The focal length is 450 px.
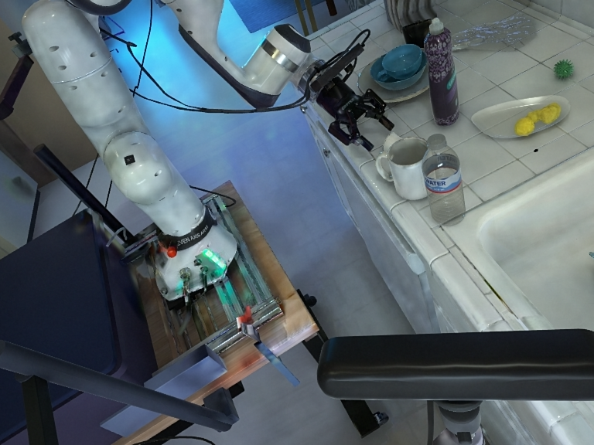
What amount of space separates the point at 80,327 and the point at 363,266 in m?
1.299

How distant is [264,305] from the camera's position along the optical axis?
98.5 centimetres

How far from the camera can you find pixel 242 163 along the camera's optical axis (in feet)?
9.023

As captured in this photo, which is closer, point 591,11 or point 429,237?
point 429,237

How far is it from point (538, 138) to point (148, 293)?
99.2 centimetres

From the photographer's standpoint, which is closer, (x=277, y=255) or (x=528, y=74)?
(x=528, y=74)

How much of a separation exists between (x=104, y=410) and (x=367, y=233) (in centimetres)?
96.4

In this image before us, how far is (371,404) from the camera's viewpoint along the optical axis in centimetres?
159.6

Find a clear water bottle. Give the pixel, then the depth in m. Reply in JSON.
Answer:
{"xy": [445, 206], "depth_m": 0.807}

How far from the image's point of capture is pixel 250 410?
1.737 m

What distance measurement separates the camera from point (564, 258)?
0.943 metres

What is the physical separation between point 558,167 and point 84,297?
98.1 cm

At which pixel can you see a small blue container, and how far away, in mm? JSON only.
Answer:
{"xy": [404, 56], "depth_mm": 1187}

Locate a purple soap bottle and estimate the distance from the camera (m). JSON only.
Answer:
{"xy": [442, 93], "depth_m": 0.948}

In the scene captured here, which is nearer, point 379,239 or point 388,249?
point 388,249

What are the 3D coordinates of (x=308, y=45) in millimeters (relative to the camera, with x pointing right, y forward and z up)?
(24, 955, 375)

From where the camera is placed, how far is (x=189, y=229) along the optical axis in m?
0.995

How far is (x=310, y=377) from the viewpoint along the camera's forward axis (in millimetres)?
1738

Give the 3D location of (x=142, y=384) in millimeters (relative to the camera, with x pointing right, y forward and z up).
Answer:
(-310, 902, -325)

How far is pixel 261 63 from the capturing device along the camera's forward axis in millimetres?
931
